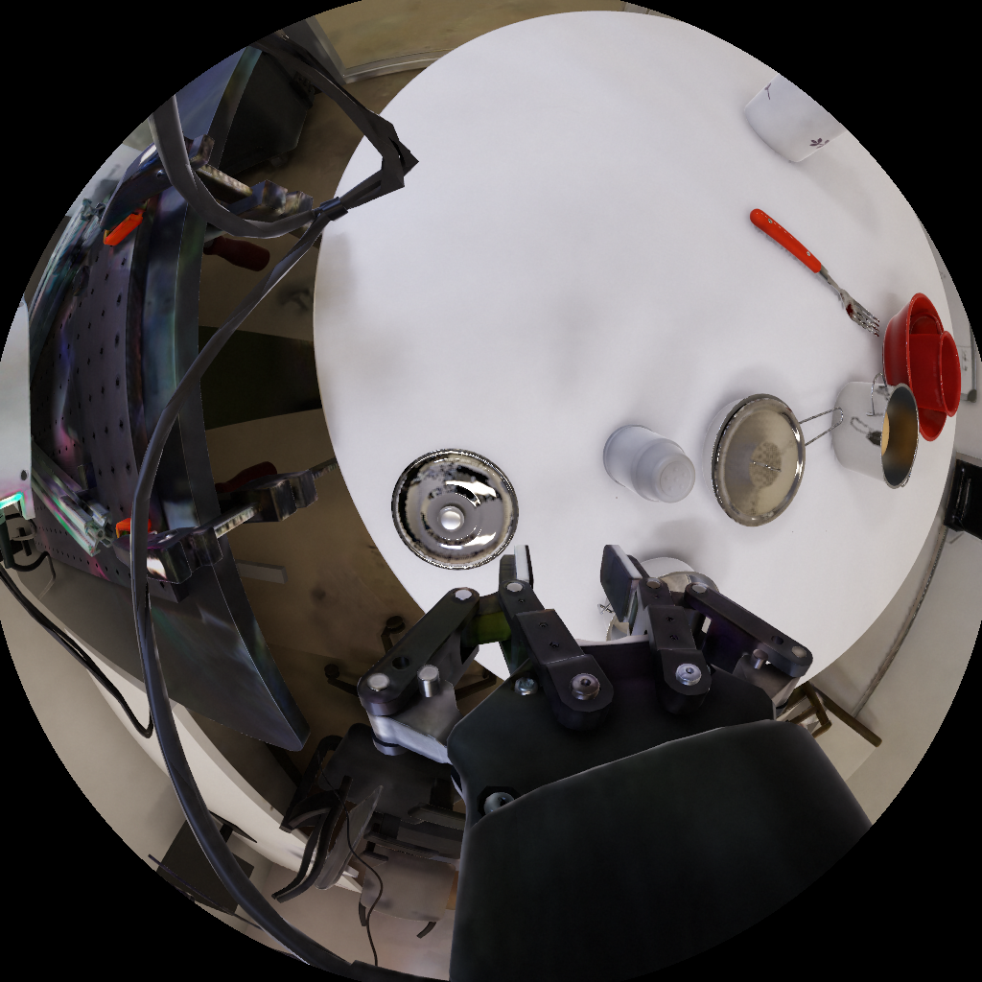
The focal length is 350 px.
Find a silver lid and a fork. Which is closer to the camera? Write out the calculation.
Silver lid: pixel (439, 490), depth ≈ 24.1 cm
Fork: pixel (798, 252), depth ≈ 16.7 cm
Comparison: 16.7 < 24.1
Closer to the camera: fork
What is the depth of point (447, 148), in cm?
17.5
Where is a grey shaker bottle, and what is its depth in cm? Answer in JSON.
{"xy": [646, 469], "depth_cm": 17.5}
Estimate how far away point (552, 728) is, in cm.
6.3
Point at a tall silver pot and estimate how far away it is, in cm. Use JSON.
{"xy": [860, 398], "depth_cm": 17.6}
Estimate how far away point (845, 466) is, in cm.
21.5
